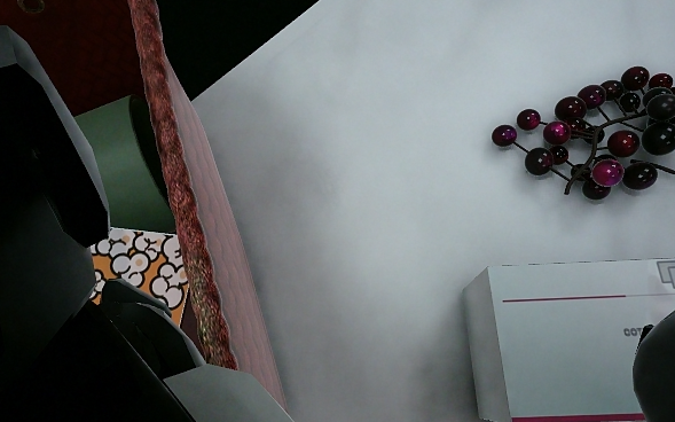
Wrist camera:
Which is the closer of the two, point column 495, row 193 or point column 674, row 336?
point column 674, row 336

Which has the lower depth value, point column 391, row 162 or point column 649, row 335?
point column 649, row 335

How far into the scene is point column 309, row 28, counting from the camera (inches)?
about 15.6 in

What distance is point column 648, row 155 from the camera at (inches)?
about 13.5 in

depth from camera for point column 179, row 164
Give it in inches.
about 6.6 in

